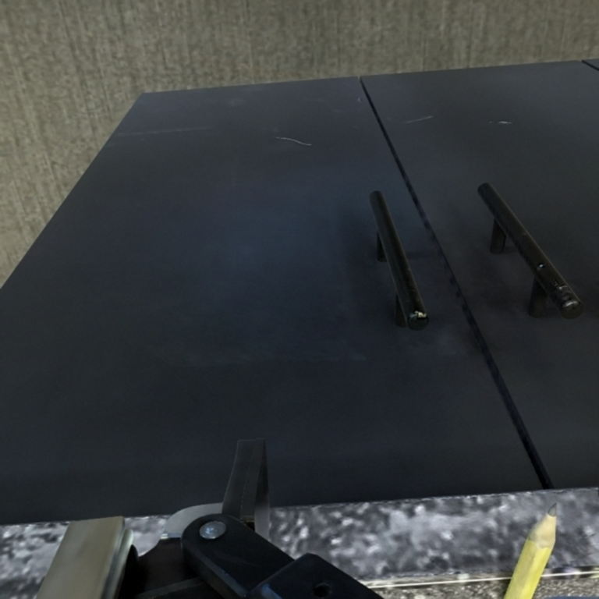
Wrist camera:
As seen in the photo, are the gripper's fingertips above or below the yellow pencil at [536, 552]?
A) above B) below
A
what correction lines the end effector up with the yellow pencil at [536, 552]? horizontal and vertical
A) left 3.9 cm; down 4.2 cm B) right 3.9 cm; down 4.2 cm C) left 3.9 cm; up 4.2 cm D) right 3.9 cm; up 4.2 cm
B
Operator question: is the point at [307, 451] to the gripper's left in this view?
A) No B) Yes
B
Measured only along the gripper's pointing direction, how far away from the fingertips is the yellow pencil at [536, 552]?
1.1 cm.
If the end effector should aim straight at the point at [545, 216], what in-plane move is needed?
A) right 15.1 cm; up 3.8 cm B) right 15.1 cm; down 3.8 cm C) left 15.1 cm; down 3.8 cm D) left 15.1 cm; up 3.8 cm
A
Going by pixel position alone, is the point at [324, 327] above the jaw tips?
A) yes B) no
A
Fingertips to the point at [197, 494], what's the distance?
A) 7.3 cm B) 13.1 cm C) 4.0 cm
B
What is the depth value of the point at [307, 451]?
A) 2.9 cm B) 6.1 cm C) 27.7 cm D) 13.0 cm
C
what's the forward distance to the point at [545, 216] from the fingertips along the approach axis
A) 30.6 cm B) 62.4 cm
A
